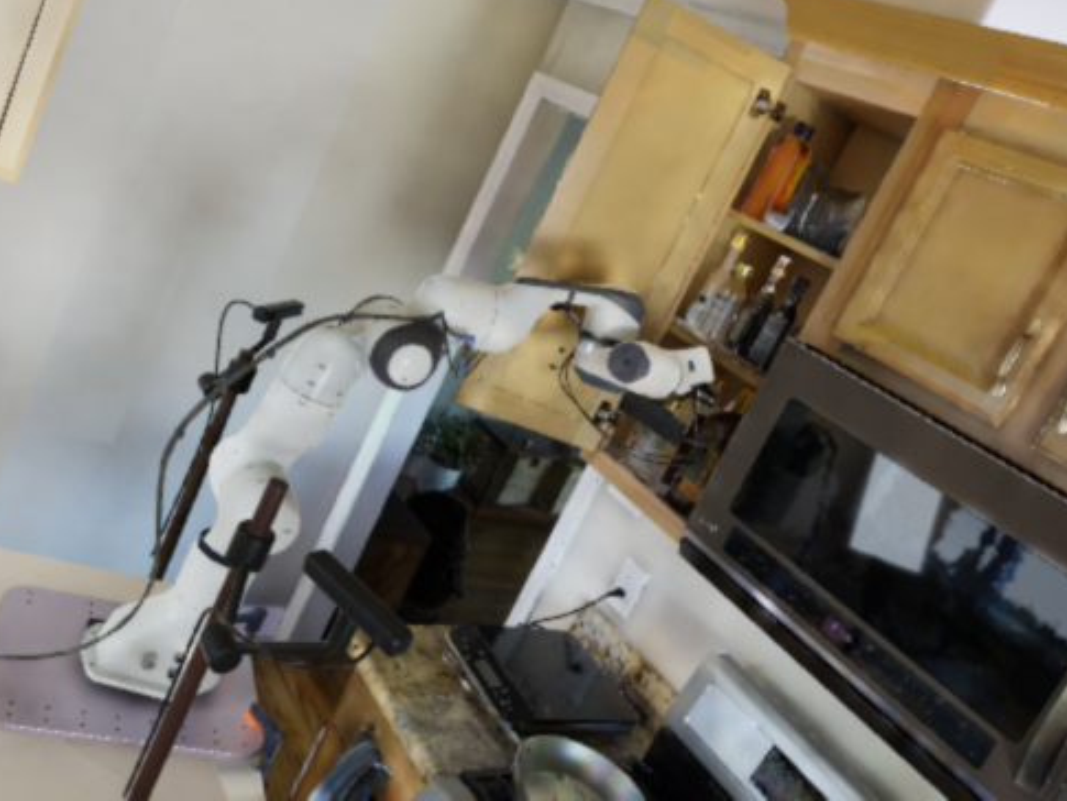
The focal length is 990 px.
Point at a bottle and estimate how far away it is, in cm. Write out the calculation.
Location: (733, 293)
Edge pixels: (709, 336), (745, 264)
Span in the image = √((745 − 709)² + (336 − 264)²) = 80 px
Physical span ≈ 15.9 cm
Distance = focal length × physical span / span in the image = 990 × 15.9 / 80 = 196.8 cm
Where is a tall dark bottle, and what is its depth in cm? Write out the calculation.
Location: (762, 309)
Edge pixels: (735, 352), (786, 257)
Span in the image = √((786 − 735)² + (352 − 257)²) = 108 px
Physical span ≈ 20.5 cm
Distance = focal length × physical span / span in the image = 990 × 20.5 / 108 = 187.9 cm
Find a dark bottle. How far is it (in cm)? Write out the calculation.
Location: (760, 355)
Edge pixels: (757, 365), (804, 277)
Span in the image = √((804 − 757)² + (365 − 277)²) = 100 px
Physical span ≈ 18.7 cm
Distance = focal length × physical span / span in the image = 990 × 18.7 / 100 = 185.1 cm
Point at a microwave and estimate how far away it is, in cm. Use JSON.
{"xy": [1013, 665], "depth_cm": 130.3}
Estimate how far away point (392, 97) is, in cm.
282.6
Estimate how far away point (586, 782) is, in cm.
182.6
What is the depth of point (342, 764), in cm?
188.2
